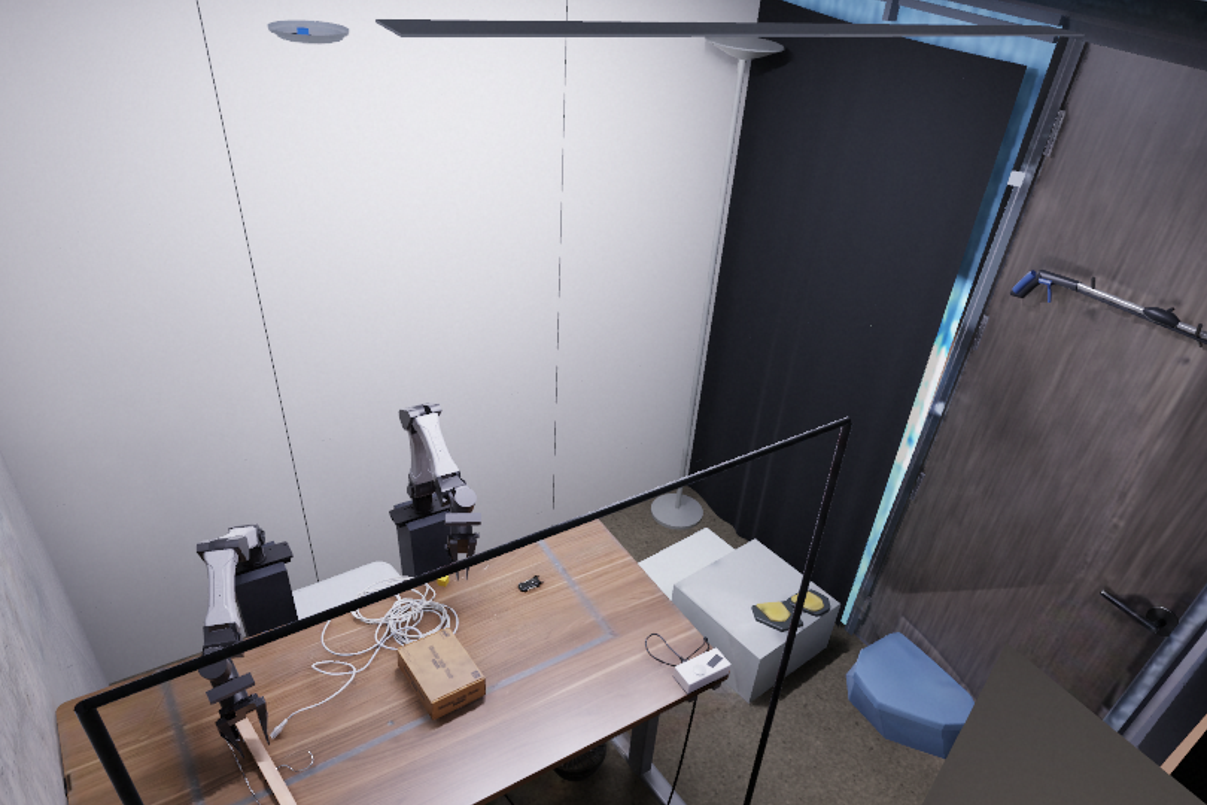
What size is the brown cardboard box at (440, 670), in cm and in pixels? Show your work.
True span ~ 21.4 cm
Edges: (420, 638), (463, 706)
Span in pixels = sqrt((463 - 420)**2 + (706 - 638)**2) = 80 px
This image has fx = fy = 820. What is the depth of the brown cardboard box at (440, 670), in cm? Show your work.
Depth = focal length * true span / span in pixels = 820 * 21.4 / 80 = 219.3 cm
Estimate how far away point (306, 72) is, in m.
2.262
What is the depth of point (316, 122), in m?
2.346
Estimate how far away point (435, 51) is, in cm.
242.4
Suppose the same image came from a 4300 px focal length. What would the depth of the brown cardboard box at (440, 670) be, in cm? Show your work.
Depth = focal length * true span / span in pixels = 4300 * 21.4 / 80 = 1150.2 cm
